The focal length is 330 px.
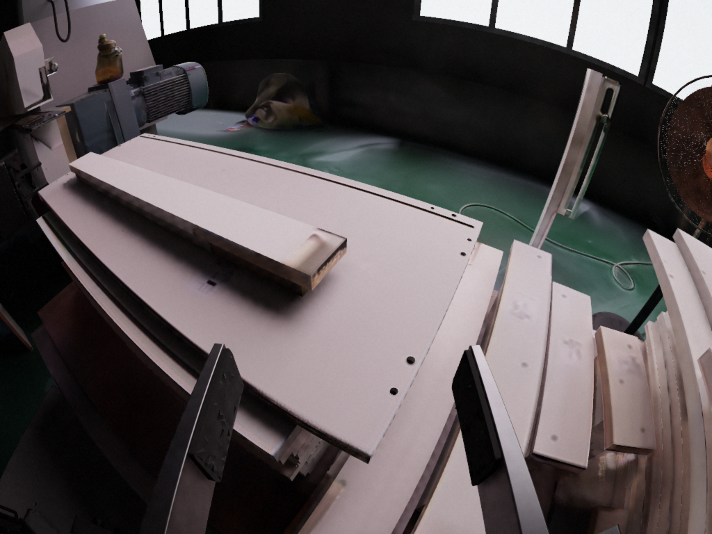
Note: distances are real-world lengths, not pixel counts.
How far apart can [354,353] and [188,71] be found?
149.1cm

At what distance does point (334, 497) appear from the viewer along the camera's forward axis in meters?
0.28

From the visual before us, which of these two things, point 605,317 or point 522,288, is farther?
point 605,317

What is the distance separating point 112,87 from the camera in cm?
84.7

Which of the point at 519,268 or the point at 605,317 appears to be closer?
the point at 519,268

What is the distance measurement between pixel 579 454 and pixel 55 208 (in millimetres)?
878

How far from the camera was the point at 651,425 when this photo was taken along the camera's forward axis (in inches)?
9.86

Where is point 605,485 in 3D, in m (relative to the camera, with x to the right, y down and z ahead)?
(0.396, 0.347, 0.326)

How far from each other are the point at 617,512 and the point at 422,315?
1.378 feet

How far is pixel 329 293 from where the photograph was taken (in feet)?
1.00

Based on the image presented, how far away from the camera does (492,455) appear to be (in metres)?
0.08

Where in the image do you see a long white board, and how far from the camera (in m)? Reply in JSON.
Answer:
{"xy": [204, 214], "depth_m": 0.336}

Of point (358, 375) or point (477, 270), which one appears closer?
point (358, 375)

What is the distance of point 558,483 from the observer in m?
0.35

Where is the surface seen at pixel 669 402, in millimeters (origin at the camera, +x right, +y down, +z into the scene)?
(450, 195, 283)

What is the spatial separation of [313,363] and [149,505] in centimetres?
19.2

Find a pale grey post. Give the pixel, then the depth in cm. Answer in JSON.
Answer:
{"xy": [591, 115], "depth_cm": 54.0}

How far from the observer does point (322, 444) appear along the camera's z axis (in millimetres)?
375

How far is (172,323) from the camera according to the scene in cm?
26.6
